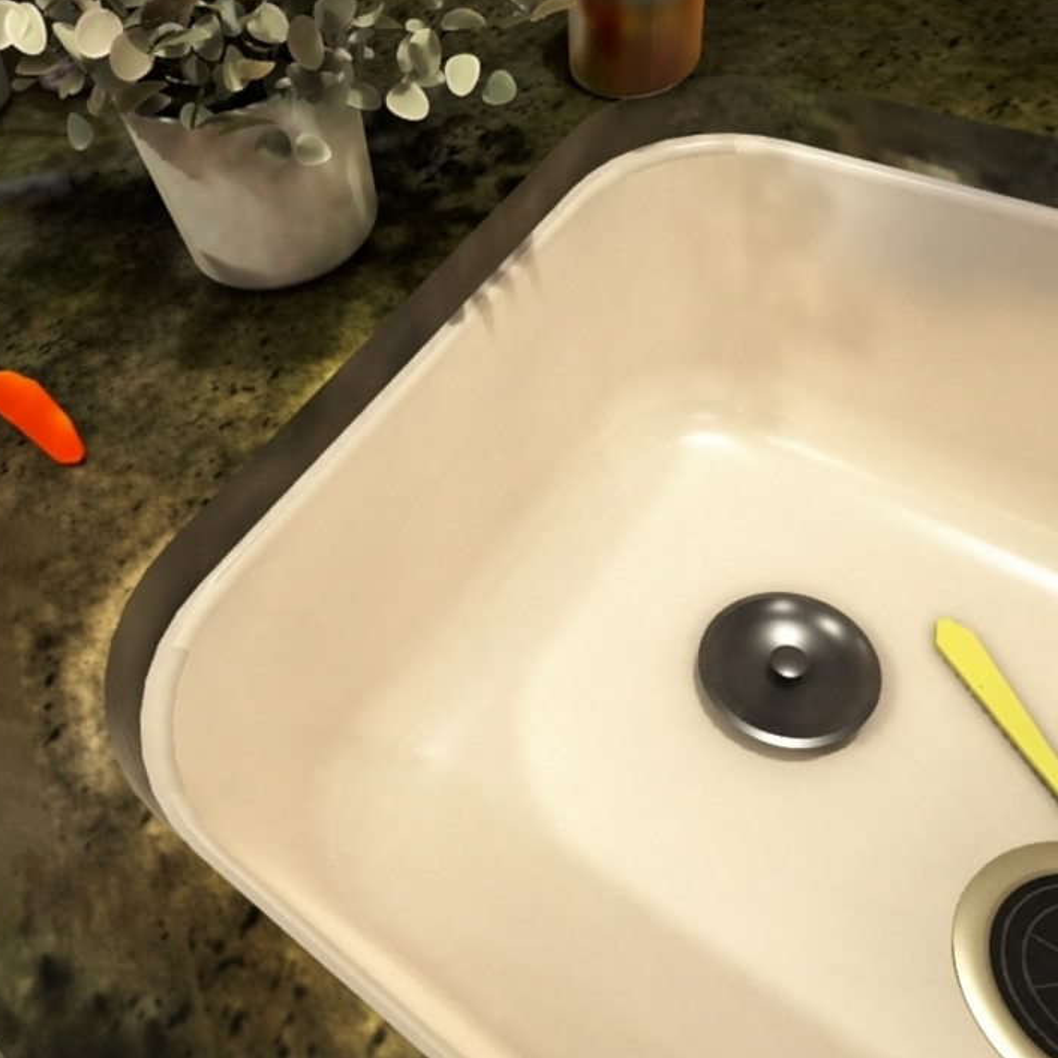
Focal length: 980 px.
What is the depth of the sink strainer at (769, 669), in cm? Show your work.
Actual span ≈ 8.8 cm
Endpoints: (698, 669), (880, 669)
Apparent span = 880 - 698 = 182 px
Distance from the camera = focal length · actual span / apparent span = 980 · 8.8 / 182 = 47.4 cm
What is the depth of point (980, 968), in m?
0.421
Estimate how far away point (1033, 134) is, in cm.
40.8
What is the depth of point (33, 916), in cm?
29.1
